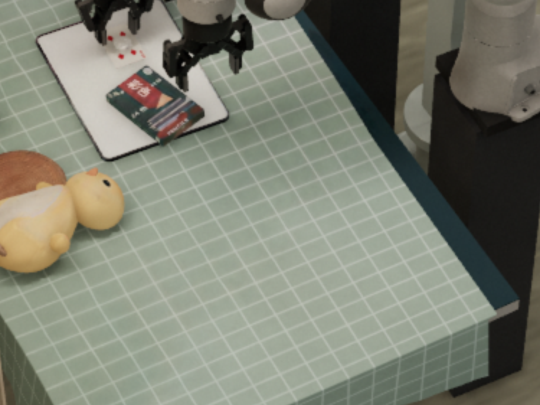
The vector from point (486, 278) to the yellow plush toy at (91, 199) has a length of 0.61m.
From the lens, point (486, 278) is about 4.35m away.
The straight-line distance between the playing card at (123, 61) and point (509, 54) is 0.63m.
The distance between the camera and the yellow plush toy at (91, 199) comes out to 4.35m.
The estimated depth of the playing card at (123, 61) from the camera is 4.62m.
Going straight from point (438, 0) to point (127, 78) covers 0.57m.
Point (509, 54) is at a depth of 4.46m.
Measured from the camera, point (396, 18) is 5.07m away.
